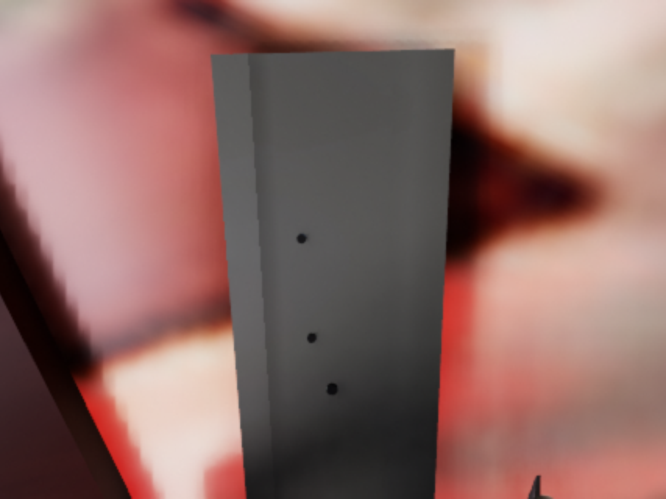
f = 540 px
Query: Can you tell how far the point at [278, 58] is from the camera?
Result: 72 millimetres or so.
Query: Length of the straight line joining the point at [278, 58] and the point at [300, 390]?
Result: Approximately 50 millimetres.
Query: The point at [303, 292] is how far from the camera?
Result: Roughly 82 millimetres from the viewpoint.
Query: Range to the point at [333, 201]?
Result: I'd estimate 78 millimetres.
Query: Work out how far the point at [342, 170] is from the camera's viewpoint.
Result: It's 76 millimetres away.
